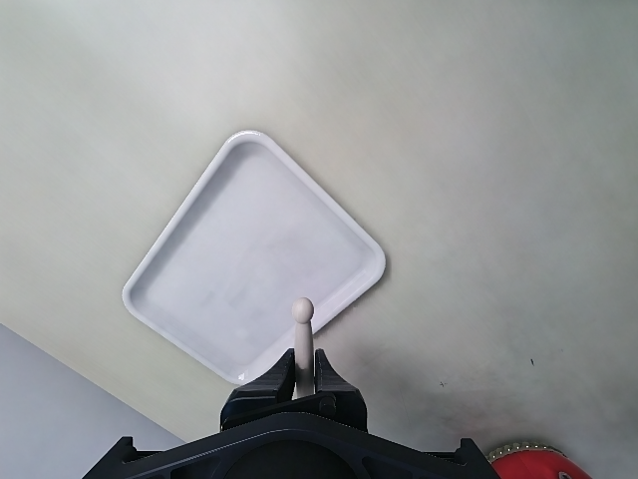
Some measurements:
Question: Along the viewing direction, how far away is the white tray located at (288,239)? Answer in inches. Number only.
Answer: 8.2

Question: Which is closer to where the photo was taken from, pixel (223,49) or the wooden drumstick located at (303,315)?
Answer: wooden drumstick located at (303,315)

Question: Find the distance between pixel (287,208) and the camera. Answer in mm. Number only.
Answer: 198

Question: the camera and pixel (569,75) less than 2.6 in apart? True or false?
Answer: False.

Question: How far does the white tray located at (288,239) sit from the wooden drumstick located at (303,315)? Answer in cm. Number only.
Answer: 9.5

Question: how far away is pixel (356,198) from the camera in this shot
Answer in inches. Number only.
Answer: 7.6

